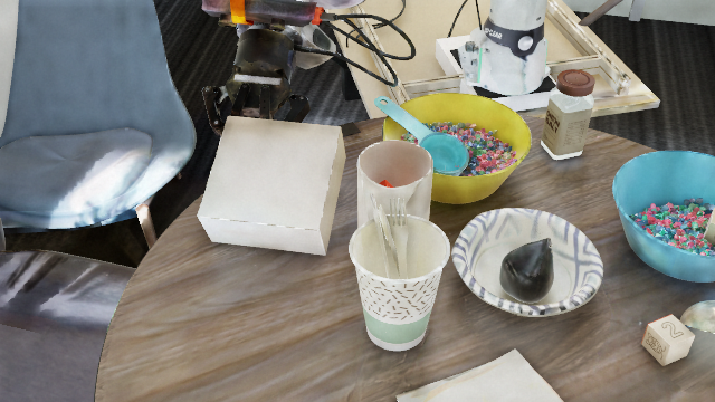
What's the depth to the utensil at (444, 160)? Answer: The range from the camera to the utensil at (444, 160) is 872 mm.
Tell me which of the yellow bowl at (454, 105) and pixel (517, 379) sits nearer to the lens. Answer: In this photo, of the yellow bowl at (454, 105) and pixel (517, 379), the one closer to the camera is pixel (517, 379).
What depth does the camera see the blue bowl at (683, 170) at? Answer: The camera sees the blue bowl at (683, 170) at a depth of 818 mm.
